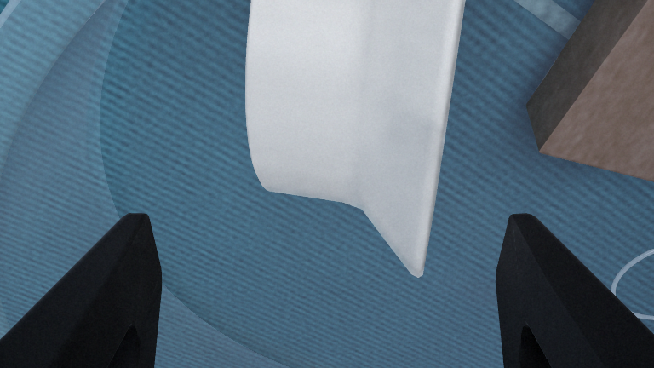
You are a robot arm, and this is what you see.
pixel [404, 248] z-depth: 9.7 centimeters
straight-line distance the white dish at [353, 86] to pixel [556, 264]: 3.1 centimeters
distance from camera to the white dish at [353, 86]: 8.8 centimeters
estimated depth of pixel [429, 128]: 8.0 centimeters
